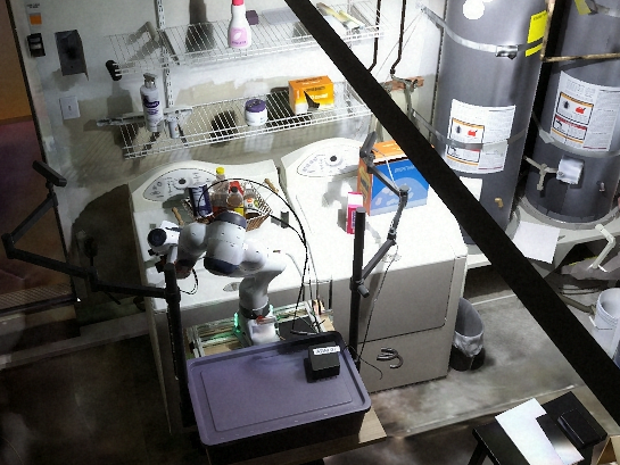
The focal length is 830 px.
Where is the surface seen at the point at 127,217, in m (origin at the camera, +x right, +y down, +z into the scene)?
(-0.894, -0.073, 4.064)

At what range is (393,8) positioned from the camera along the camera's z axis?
151.65 inches

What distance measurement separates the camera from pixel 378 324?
3708 mm

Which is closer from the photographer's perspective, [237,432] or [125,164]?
[237,432]

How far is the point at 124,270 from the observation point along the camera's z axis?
425.7cm

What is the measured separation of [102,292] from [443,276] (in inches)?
70.74

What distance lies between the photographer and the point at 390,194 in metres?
3.597

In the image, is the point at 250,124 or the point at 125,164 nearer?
the point at 250,124

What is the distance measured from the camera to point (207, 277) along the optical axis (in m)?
3.368

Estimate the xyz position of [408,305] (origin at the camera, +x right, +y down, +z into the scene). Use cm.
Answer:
(44.2, 32.5, 368.1)

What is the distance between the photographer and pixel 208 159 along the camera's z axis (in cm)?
401.7

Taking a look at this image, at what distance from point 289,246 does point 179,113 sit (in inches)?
31.35

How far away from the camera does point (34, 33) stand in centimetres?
335.4

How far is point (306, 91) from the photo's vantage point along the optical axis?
3628 millimetres

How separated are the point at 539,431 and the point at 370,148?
1.251 m

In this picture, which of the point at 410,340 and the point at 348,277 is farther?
the point at 410,340

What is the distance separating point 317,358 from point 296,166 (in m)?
1.151
